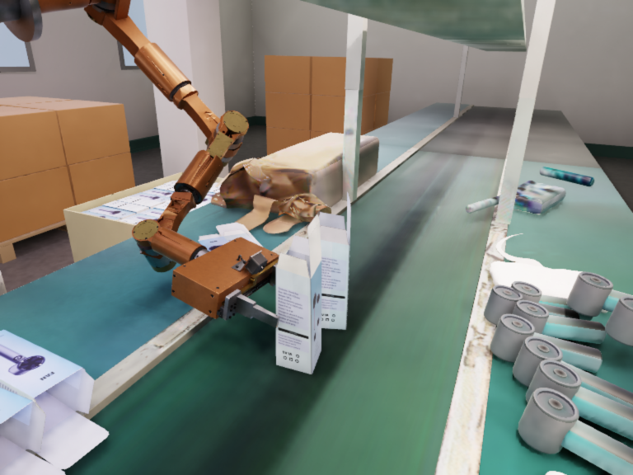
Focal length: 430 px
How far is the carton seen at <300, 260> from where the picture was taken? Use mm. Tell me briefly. Around 555 mm.
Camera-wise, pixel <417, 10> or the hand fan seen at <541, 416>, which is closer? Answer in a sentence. The nearer one is the hand fan seen at <541, 416>.
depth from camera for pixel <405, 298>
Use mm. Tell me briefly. Approximately 826 mm.
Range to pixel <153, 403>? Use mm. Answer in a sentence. That's 565 mm.
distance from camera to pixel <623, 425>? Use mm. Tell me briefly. Roughly 509 mm.
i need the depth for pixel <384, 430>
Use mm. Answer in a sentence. It's 533 mm away.
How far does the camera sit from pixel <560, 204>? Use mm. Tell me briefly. 1384 mm from the camera.
